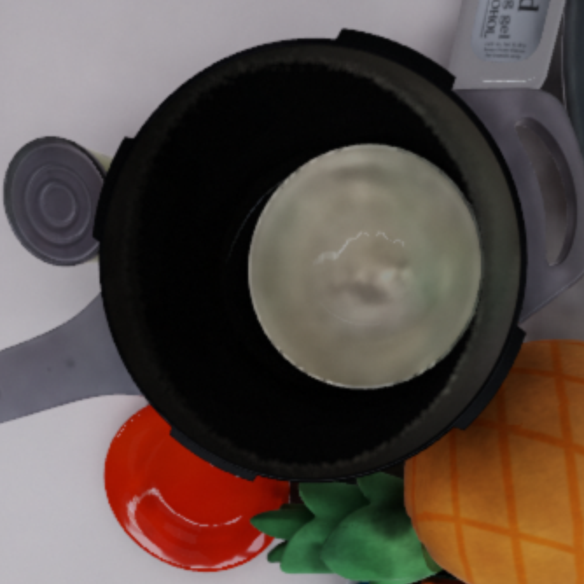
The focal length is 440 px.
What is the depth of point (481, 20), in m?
0.151
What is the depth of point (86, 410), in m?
0.245
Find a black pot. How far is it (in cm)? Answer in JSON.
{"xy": [158, 228], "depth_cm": 14.7}
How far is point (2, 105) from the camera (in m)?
0.217
